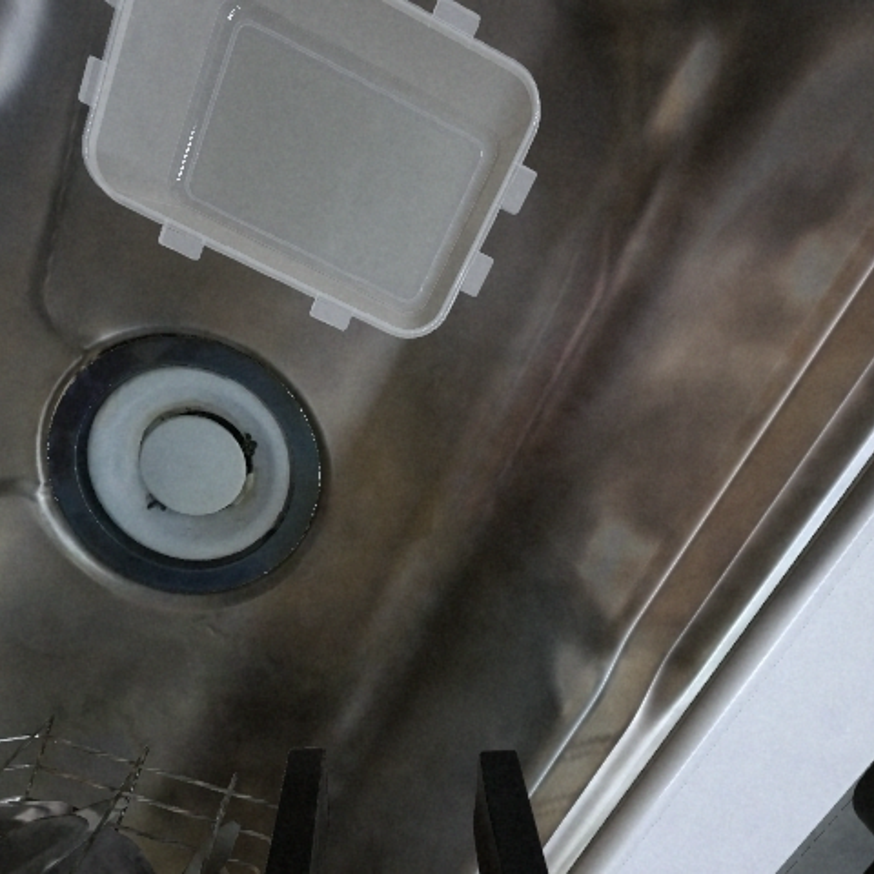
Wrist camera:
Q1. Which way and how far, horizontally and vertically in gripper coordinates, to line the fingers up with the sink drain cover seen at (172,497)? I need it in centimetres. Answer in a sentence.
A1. It's 16.2 cm left and 5.9 cm down in the gripper's frame.

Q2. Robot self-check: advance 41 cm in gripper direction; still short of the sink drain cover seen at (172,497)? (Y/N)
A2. N

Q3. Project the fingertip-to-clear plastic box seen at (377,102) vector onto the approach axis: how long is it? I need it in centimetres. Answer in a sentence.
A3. The approach-axis offset between the TCP and the clear plastic box seen at (377,102) is 24.8 cm.

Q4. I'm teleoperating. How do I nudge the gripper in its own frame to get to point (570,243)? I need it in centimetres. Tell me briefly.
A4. Move 9.9 cm right, 11.2 cm up and 24.3 cm forward.

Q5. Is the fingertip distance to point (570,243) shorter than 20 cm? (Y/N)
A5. N

